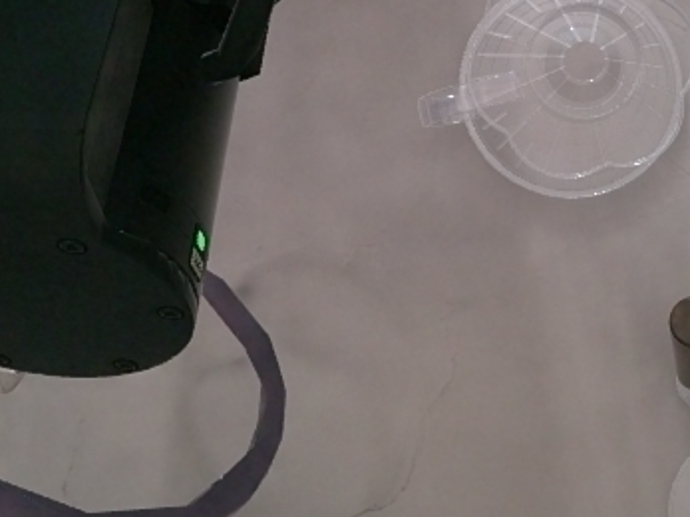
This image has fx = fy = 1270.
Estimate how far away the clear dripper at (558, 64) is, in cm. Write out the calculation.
Real size ≈ 9.5 cm
Edge pixels: (485, 14), (671, 141)
Size in pixels = √((671 - 485)² + (141 - 14)²) = 225 px
Depth = focal length × real size / size in pixels = 1270 × 9.5 / 225 = 53.6 cm
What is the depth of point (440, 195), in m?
0.609
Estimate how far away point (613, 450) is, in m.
0.591
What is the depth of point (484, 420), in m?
0.595
